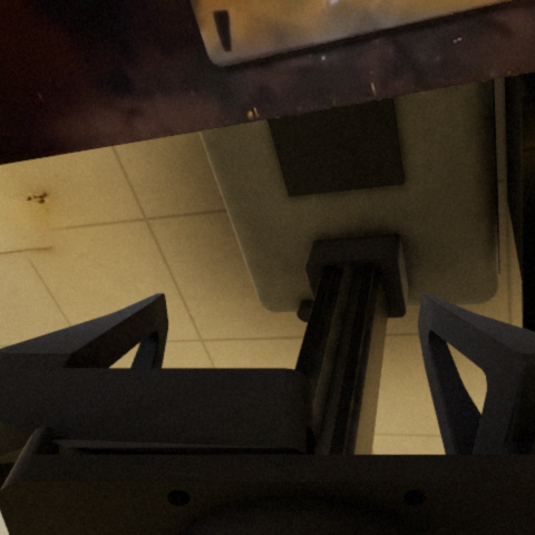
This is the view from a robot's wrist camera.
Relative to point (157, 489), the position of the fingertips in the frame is higher.
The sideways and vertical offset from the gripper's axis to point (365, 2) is 34 mm right and 91 mm up.
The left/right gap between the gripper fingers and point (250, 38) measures 21 mm left.
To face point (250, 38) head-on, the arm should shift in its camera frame up.
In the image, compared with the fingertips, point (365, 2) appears higher.
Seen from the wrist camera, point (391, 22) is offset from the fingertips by 47 mm right.
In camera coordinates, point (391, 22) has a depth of 264 mm.
